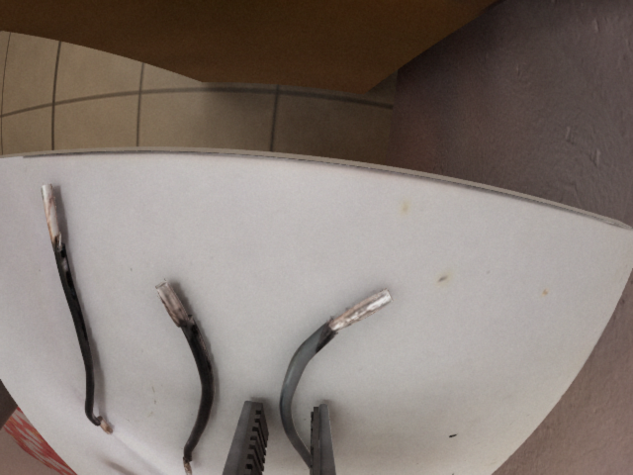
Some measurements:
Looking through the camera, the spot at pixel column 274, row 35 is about 11.7 inches away.
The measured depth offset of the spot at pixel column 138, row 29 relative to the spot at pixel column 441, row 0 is 3.5 inches.
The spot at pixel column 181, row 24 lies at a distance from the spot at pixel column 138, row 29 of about 2.3 inches.
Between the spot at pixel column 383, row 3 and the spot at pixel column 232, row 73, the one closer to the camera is the spot at pixel column 383, row 3.
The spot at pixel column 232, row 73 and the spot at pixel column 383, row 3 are 19.7 inches apart.
